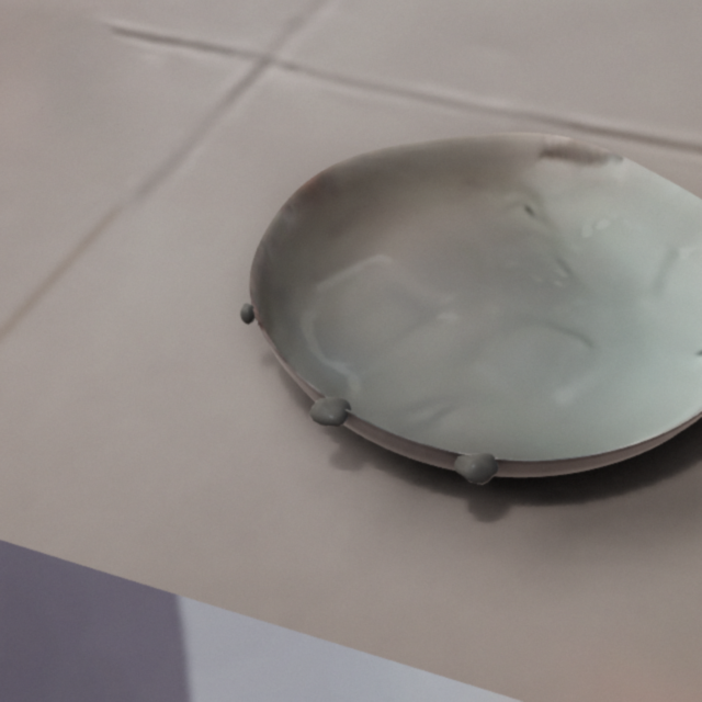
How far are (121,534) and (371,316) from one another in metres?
0.11

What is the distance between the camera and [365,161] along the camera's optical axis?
425 millimetres

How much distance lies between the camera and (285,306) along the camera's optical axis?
0.39 meters

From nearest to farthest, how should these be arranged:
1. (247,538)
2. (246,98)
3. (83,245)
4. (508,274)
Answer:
(247,538)
(508,274)
(83,245)
(246,98)

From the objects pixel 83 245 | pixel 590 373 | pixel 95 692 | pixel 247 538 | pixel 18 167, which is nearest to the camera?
pixel 95 692

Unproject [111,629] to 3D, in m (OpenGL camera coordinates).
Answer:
(-0.059, -0.069, -0.311)

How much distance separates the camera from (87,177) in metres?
0.46

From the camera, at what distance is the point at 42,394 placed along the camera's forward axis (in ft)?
1.23

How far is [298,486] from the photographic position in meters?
0.34

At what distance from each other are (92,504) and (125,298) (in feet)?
0.29

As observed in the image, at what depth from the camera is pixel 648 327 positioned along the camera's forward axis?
14.68 inches

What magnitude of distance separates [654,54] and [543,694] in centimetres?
30.7

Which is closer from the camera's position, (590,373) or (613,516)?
(613,516)

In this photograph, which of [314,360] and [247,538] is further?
[314,360]

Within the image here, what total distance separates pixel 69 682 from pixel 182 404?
9.6cm

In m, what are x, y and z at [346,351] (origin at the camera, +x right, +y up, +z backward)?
(-0.001, 0.000, -0.376)

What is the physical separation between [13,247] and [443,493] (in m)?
0.18

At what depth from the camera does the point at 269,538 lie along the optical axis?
0.33 metres

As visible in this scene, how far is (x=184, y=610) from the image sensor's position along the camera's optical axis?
314mm

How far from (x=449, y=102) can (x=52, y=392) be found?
0.666 ft

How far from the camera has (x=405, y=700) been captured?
11.53 inches

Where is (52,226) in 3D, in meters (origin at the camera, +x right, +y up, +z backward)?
(-0.104, 0.043, -0.437)

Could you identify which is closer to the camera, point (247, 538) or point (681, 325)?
point (247, 538)
